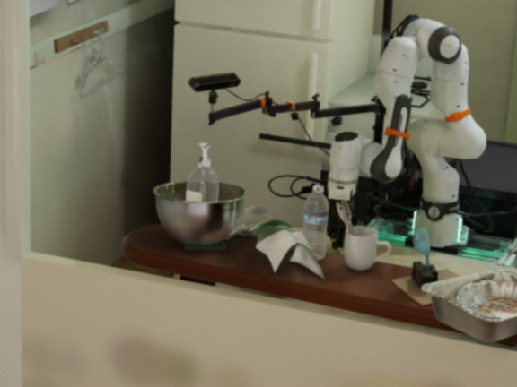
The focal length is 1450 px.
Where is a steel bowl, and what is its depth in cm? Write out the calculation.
Position in the image: (194, 223)
Endpoints: (157, 211), (241, 215)
Span in the image = √((241 − 157)² + (215 − 211)²) = 84 px
True span ≈ 22.6 cm
Distance = focal length × true span / span in the image = 1450 × 22.6 / 84 = 390.1 cm
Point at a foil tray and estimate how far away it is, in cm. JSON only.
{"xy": [488, 331], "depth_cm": 337.3}
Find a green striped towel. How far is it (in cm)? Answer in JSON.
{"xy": [274, 245], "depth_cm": 377.7}
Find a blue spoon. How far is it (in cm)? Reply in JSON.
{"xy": [418, 244], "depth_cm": 366.0}
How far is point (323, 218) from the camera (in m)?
3.819
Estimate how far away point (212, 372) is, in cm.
382.6
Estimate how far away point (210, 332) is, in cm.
379.2
